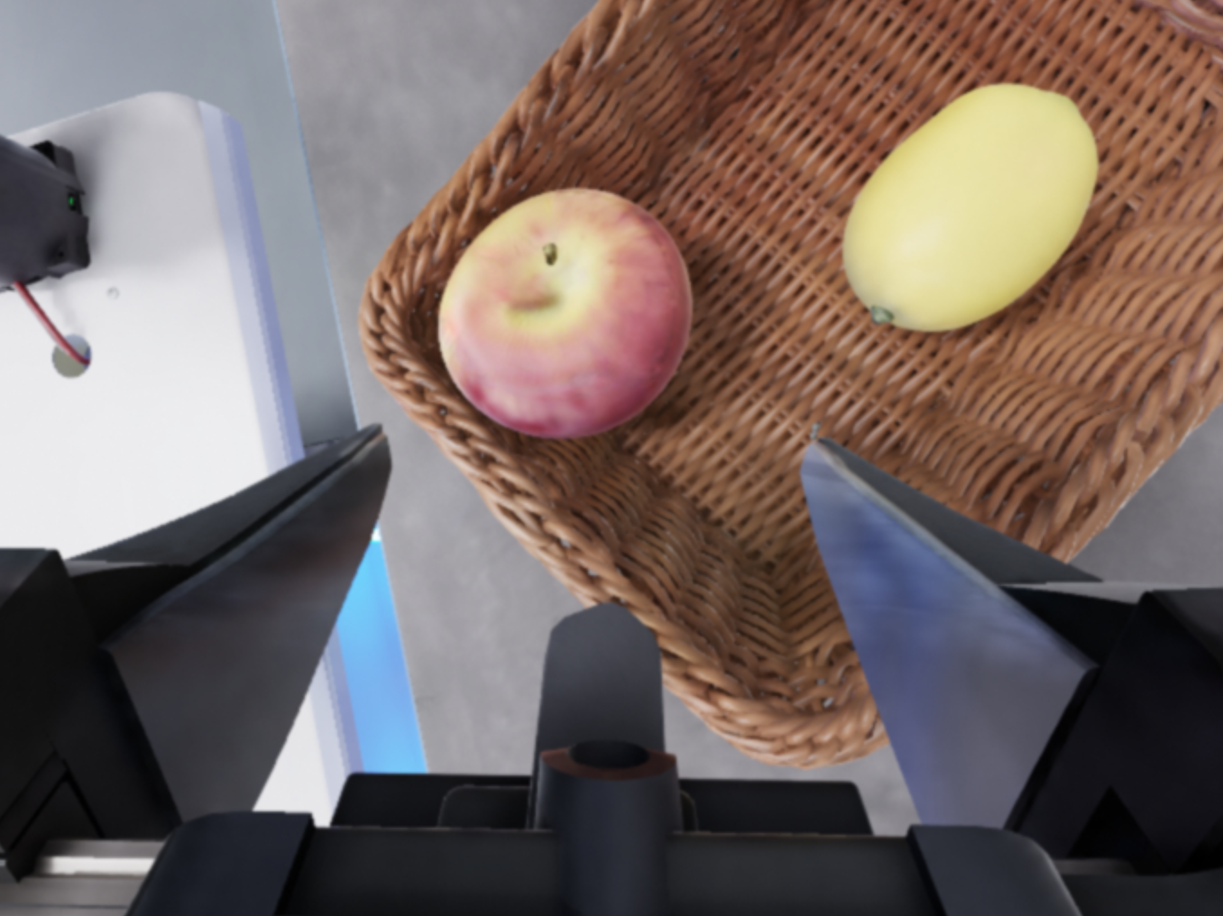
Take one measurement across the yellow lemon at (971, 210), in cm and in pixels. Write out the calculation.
Physical size ≈ 5.3 cm
Edge pixels: (910, 135), (1032, 284)
Apparent size = √((1032 − 910)² + (284 − 135)²) = 193 px
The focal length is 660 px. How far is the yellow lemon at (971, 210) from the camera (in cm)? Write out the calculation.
Distance from the camera = focal length × physical size ÷ apparent size = 660 × 5.3 ÷ 193 = 18.1 cm
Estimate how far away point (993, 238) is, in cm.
17.0
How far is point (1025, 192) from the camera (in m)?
0.168
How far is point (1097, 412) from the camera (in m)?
0.179
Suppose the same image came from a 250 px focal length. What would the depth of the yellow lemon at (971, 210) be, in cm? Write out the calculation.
Distance from the camera = focal length × physical size ÷ apparent size = 250 × 5.3 ÷ 193 = 6.9 cm
